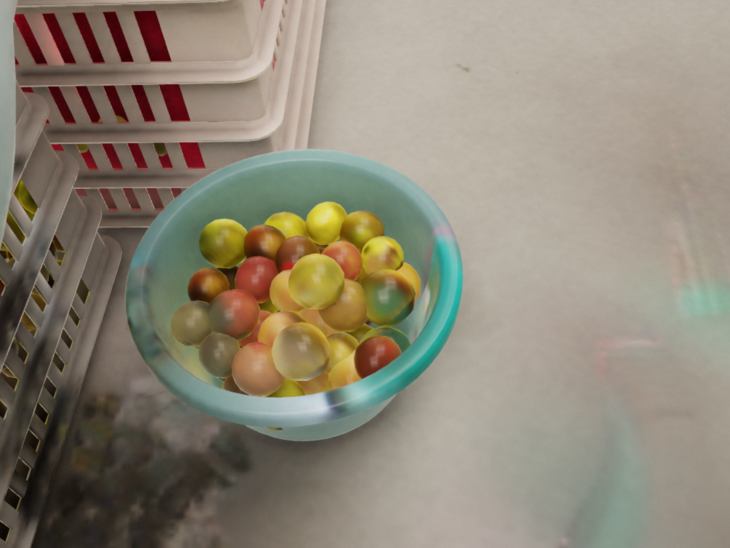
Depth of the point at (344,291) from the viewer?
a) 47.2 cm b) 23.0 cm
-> a
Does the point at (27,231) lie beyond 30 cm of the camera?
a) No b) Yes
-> b
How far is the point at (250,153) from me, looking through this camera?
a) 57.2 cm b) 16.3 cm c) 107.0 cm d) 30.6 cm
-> a
